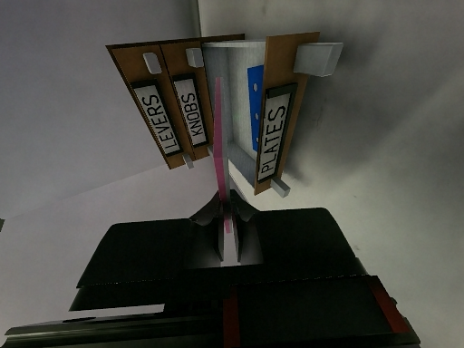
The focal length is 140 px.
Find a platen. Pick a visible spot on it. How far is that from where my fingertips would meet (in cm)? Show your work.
Where the fingertips would meet: at (226, 188), depth ≈ 14.5 cm
Platen: at (219, 159), depth ≈ 7.4 cm
Forward = object depth - fingertip depth = 7.4 - 14.5 = -7.1 cm
Right of the fingertips ≈ -0.1 cm
Down from the fingertips ≈ -2.2 cm
Total distance = √(forward² + right² + down²) = √((-7.1)² + (-0.1)² + (-2.2)²) = 7.4 cm
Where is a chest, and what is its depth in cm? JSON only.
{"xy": [301, 61], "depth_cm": 12.4}
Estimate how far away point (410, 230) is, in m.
0.139
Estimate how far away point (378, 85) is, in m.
0.121
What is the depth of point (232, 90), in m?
0.285
